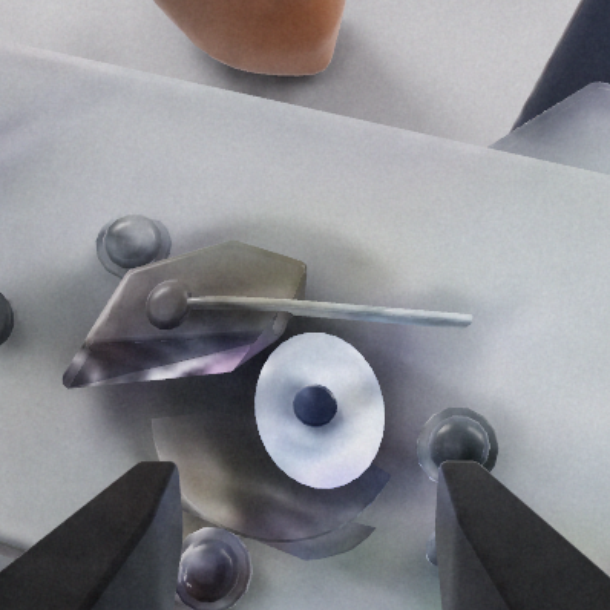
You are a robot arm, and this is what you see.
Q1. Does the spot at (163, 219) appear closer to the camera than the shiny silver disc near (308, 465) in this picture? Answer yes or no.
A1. no

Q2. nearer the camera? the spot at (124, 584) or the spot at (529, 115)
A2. Of the spot at (124, 584) and the spot at (529, 115), the one in front from the camera's view is the spot at (124, 584).

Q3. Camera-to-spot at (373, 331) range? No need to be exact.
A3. Looking through the camera, the spot at (373, 331) is about 5 in away.

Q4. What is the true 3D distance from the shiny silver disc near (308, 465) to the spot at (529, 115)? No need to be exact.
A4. A string stretched from the shiny silver disc near (308, 465) to the spot at (529, 115) would measure 3 in.

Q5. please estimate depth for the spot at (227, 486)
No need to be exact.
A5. From the look of it, the spot at (227, 486) is 5 in from the camera.

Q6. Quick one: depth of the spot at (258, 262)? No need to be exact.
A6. The distance from the camera to the spot at (258, 262) comes out to 5 in.

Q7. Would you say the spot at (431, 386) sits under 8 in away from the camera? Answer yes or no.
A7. yes

